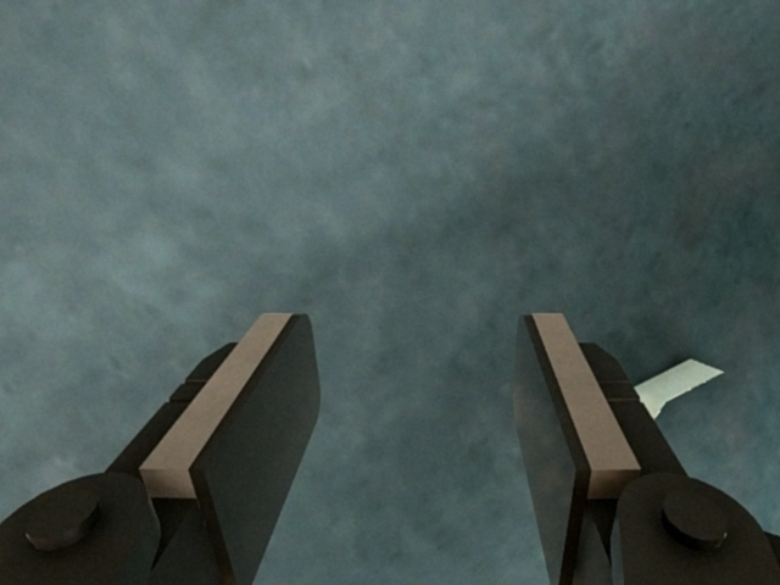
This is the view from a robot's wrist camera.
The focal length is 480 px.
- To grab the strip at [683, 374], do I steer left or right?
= right
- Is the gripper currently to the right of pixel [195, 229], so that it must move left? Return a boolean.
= True
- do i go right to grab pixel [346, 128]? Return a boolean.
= False
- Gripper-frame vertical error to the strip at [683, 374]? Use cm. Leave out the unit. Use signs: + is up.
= -6.1
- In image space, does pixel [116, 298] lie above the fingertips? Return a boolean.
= True
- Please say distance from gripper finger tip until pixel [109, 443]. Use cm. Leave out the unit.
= 14.1
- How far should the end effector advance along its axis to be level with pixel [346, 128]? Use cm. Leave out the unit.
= 10.0
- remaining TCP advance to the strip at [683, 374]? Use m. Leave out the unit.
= 0.088
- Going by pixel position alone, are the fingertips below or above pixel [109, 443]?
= Above
